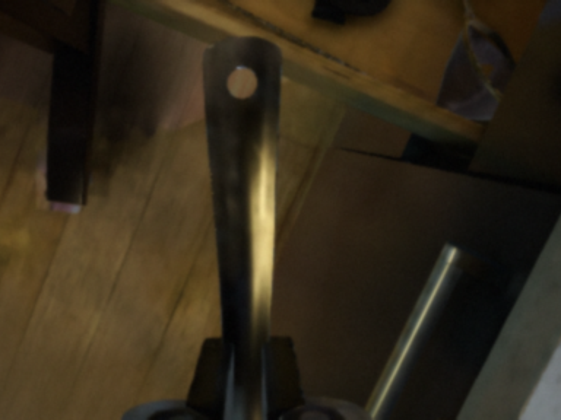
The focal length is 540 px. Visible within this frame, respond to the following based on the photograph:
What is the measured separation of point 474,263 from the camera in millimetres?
267

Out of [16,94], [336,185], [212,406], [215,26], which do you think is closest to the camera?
[212,406]

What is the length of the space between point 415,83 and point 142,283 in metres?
0.795

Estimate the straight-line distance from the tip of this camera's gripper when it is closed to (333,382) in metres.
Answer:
0.341

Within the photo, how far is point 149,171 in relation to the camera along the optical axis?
108.5 cm

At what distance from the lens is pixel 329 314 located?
546mm

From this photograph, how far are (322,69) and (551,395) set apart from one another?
26.5 centimetres

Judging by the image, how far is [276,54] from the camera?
0.117 meters

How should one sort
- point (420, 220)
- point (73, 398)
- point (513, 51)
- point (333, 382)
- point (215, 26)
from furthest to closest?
1. point (73, 398)
2. point (513, 51)
3. point (333, 382)
4. point (420, 220)
5. point (215, 26)

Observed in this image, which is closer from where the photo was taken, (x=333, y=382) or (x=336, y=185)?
(x=333, y=382)

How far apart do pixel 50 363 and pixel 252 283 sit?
115.9cm

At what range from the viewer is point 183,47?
3.460ft

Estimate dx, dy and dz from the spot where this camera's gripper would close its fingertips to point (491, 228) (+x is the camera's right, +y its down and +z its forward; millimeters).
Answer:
(125, -29, 177)

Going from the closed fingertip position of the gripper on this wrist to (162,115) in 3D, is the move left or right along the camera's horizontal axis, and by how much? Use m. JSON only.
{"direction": "left", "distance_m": 0.225}

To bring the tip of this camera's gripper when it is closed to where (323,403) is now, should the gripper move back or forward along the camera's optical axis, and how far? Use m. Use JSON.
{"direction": "back", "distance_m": 0.028}

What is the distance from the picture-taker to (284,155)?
3.601ft

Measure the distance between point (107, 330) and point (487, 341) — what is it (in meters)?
0.994

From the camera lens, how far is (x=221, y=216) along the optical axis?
0.393ft

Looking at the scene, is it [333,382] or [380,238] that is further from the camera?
[380,238]

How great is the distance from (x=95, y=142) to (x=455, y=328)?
920 millimetres

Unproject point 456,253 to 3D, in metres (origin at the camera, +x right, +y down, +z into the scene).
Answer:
(0.084, 0.021, 0.266)

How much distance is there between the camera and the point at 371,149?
2.193 feet

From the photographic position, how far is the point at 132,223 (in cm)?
109.8

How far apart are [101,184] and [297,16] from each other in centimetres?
72.7

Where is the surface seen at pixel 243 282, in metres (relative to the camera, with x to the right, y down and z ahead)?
(-0.008, 0.016, 0.122)

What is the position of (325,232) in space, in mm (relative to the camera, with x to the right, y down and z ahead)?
(58, 30, 721)

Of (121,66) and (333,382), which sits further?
(121,66)
